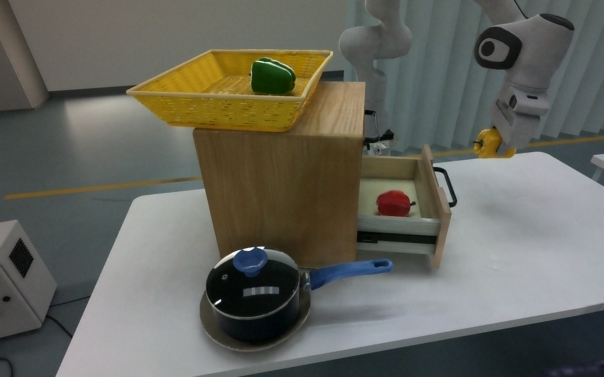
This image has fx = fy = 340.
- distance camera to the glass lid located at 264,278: 23.9 in
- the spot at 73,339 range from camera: 25.2 in
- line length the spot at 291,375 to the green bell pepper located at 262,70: 45.2 in
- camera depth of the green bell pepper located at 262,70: 27.9 in
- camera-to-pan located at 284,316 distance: 23.5 in
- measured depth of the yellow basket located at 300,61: 33.7 in
